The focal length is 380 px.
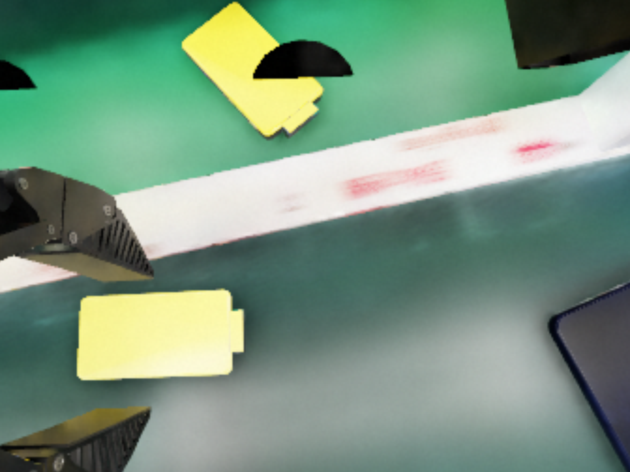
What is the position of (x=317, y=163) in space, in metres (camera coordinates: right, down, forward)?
(-0.001, -0.045, 0.250)

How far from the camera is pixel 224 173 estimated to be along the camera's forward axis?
247mm

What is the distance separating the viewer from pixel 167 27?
0.913 feet

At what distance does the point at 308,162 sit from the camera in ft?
0.821

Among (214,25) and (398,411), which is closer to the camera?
(398,411)

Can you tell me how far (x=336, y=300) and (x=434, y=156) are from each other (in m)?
0.111

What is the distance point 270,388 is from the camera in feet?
0.726

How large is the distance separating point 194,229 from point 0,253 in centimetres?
14.5

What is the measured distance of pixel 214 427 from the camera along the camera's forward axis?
0.703 ft

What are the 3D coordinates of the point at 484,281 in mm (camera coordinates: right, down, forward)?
(102, 30, 242)

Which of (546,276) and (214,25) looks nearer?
(546,276)

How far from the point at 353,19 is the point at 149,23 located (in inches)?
5.80

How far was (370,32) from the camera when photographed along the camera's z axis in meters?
0.280

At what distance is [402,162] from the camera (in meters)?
0.252

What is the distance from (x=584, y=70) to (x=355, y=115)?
0.499 ft

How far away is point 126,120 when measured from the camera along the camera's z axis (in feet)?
0.849

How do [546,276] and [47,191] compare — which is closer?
[47,191]

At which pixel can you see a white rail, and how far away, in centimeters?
(510,133), 25.9 centimeters
